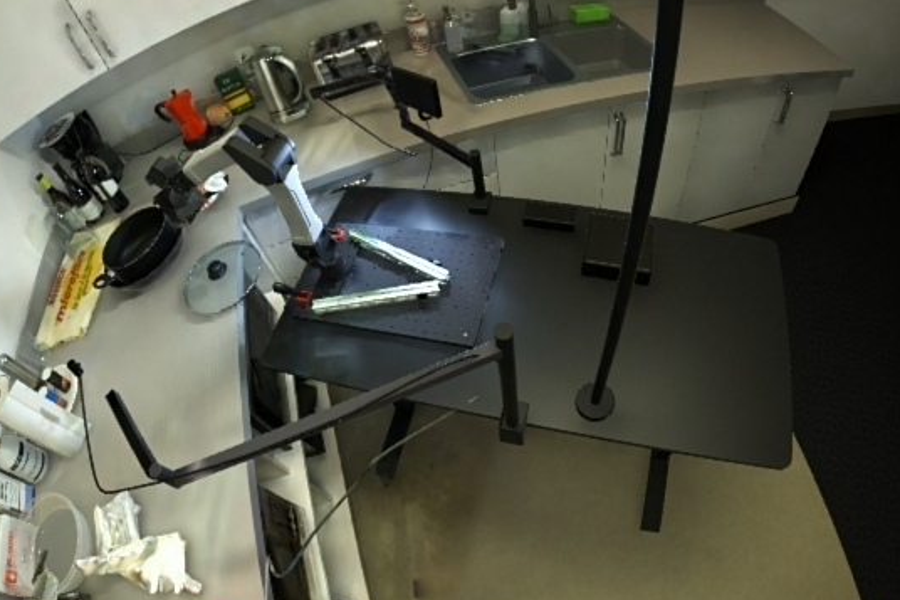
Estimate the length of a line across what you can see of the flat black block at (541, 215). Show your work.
True size ≈ 12.8 cm
Endpoints: (523, 213), (575, 220)
Size in pixels = √((575 - 523)² + (220 - 213)²) = 52 px
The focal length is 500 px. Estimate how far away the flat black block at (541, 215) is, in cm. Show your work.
Distance from the camera = focal length · true size / size in pixels = 500 · 12.8 / 52 = 123.1 cm
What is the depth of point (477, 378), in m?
1.032
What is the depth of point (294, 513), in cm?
127.4
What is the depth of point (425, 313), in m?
1.120
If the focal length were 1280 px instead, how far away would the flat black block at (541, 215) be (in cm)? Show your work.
Distance from the camera = focal length · true size / size in pixels = 1280 · 12.8 / 52 = 315.1 cm
